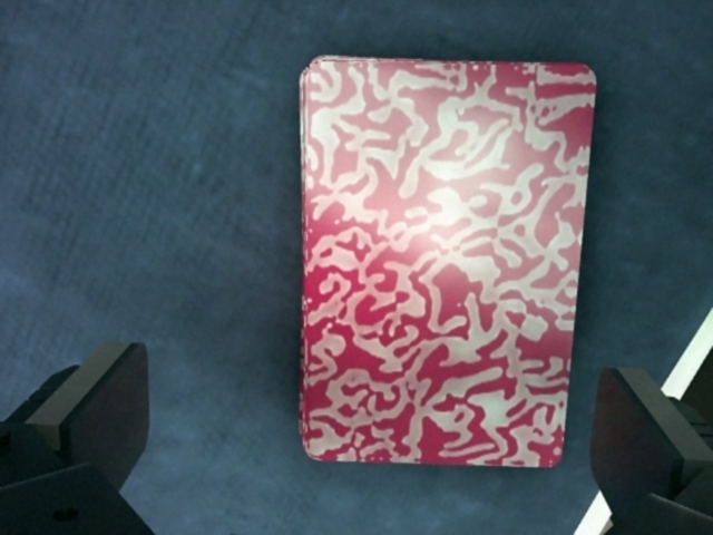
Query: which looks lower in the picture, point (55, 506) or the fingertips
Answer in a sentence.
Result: In the picture, point (55, 506) appears lower than the fingertips.
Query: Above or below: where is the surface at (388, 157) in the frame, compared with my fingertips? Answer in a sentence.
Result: In the frame, the surface at (388, 157) is above the fingertips.
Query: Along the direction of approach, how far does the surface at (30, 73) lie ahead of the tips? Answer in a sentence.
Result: The fingertips would draw level with the surface at (30, 73) after a forward move of 1.2 inches.
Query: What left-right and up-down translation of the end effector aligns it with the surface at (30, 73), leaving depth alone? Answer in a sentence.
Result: Aiming the tool tip at the surface at (30, 73) without moving forward requires 3.0 inches to the left and 2.4 inches up.
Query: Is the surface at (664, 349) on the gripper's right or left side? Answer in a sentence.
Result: With the gripper as reference, the surface at (664, 349) sits to the right.
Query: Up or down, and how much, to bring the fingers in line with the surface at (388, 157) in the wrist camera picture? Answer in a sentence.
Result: The TCP, moving up or down in the tool frame to center on the surface at (388, 157), needs to go 1.7 inches up.
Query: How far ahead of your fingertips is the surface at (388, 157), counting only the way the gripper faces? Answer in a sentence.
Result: The forward offset of the surface at (388, 157) from the gripper's fingertips along the approach axis is 0.6 inches.
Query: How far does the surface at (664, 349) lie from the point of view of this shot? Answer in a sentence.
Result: From the lens, the surface at (664, 349) is about 7.2 inches away.
